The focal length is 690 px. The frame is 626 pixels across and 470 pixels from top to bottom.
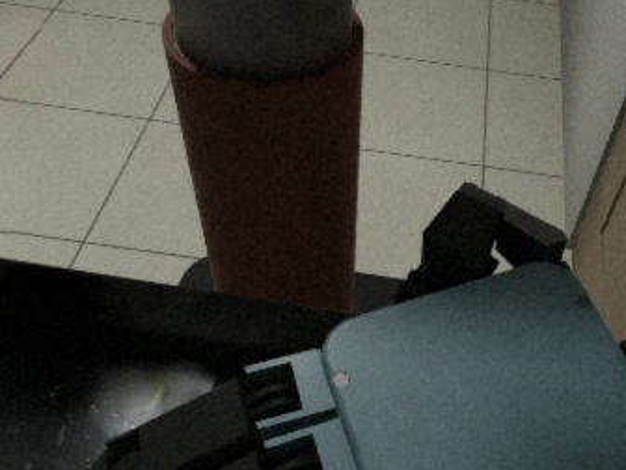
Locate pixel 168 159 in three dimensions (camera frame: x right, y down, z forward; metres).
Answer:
(-0.341, -0.173, 1.787)

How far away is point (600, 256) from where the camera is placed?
127.5 centimetres

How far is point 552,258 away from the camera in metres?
0.227

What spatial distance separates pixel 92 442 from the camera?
1.086ft

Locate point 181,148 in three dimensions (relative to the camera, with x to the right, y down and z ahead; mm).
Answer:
(-314, -204, 1817)

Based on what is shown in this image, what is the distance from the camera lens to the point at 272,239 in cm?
63.1

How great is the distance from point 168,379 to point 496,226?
19.6 centimetres

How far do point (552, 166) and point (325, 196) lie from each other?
1.306 meters

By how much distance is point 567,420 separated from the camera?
18.8 centimetres

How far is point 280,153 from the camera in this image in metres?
0.562

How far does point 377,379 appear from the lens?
0.203 m

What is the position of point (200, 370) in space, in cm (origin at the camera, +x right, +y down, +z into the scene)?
(-5.5, 7.1, 35.7)

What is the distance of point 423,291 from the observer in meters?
0.240

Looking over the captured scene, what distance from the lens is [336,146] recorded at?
1.913 feet

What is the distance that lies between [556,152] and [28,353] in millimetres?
1660

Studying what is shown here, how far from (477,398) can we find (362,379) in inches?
1.38
